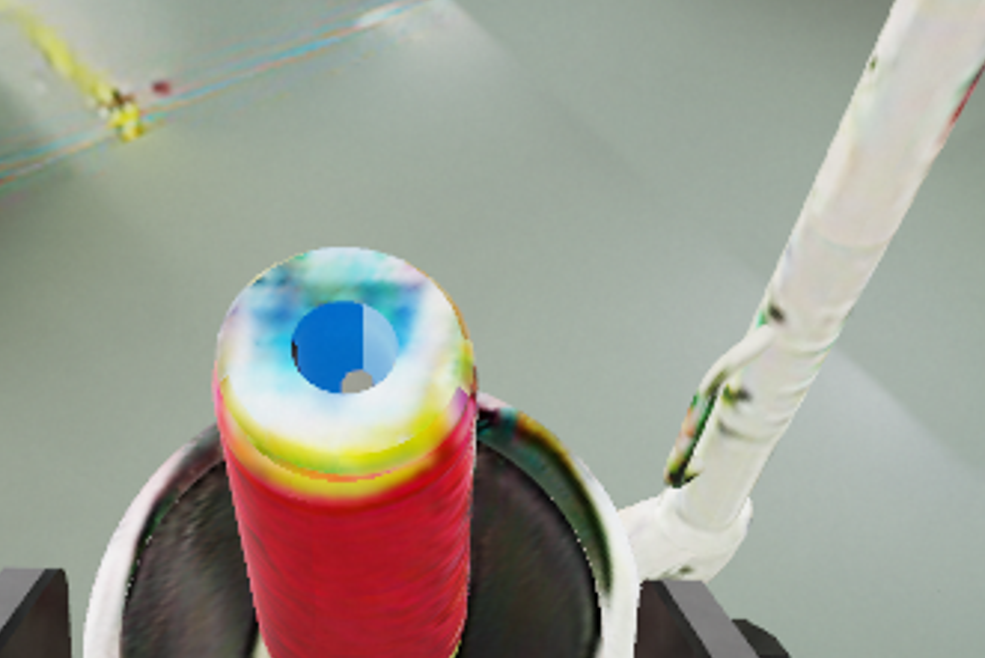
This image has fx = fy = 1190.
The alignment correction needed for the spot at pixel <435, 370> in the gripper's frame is 0.5 inches to the right and 1.1 inches up.
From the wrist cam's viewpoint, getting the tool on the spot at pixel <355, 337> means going up.
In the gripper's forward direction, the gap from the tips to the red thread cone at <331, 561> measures 1.6 inches.
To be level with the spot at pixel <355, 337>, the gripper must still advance 1.9 inches.
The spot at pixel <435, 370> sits 7.1 inches from the camera.
